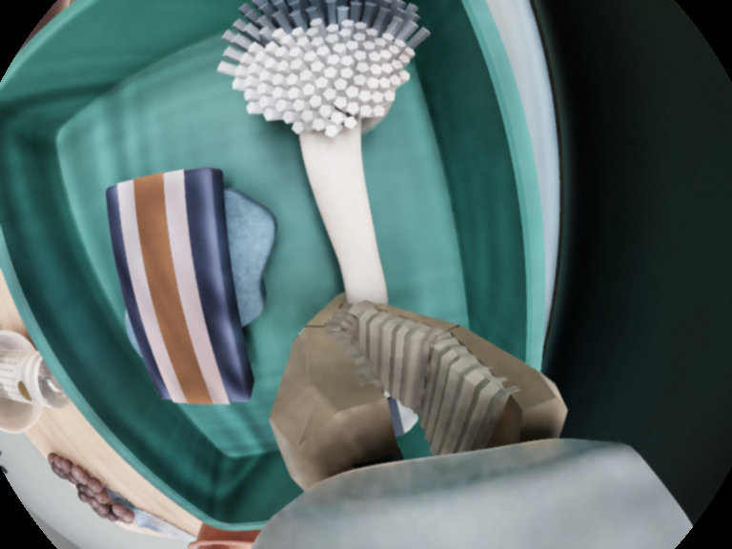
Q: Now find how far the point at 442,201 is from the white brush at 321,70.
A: 0.118m
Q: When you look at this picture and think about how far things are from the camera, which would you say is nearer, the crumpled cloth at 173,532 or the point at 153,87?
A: the point at 153,87
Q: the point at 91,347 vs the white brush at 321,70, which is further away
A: the point at 91,347
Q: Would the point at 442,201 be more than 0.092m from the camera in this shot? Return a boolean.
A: true
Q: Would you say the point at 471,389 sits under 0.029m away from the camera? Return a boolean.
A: false
